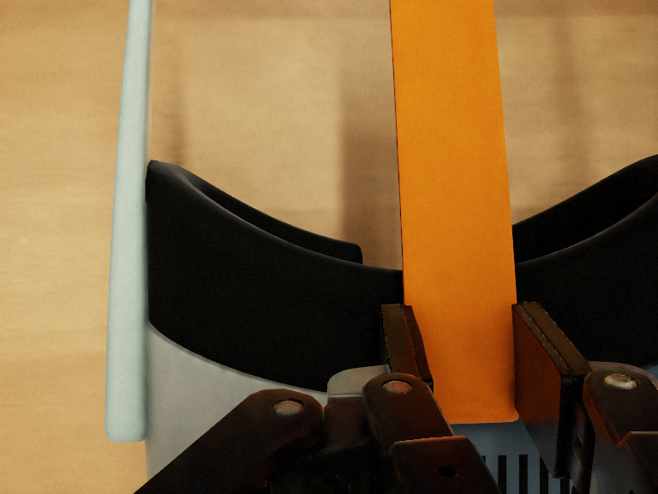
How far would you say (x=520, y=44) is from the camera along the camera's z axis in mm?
301

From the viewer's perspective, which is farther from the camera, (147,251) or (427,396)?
(147,251)

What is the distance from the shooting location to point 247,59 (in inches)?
11.83

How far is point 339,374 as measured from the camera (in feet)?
0.457

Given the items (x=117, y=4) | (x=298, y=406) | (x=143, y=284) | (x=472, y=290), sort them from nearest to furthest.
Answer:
(x=298, y=406) → (x=472, y=290) → (x=143, y=284) → (x=117, y=4)

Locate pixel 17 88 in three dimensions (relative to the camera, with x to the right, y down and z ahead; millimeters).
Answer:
(-126, -64, 301)

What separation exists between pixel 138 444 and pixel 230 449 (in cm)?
21.9

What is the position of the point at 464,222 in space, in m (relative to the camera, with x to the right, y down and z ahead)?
(0.031, -0.005, 0.166)

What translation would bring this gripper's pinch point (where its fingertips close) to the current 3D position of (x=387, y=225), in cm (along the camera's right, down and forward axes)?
(-0.5, -3.1, 13.5)

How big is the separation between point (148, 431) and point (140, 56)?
0.095m

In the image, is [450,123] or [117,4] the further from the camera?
[117,4]

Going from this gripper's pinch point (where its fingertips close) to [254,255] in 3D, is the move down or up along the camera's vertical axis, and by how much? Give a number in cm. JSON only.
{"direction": "up", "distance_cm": 2.0}

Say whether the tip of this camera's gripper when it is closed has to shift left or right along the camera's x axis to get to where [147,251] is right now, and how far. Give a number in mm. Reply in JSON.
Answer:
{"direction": "left", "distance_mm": 77}

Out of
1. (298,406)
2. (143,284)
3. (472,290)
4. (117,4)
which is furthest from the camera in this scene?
(117,4)

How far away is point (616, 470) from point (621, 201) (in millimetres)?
144

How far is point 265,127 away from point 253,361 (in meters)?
0.146

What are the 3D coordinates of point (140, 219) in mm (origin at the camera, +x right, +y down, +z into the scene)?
(-47, -7, 185)

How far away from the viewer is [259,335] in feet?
0.580

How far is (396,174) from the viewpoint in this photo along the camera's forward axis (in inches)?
11.94

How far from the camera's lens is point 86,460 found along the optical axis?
30.9cm

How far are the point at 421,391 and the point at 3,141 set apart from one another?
0.242 m

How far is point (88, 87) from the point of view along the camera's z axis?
301 millimetres

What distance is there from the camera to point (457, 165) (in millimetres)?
169

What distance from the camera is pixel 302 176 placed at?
30.3cm

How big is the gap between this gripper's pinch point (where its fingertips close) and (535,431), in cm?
2.9

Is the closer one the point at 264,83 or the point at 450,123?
the point at 450,123

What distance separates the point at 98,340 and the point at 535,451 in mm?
195
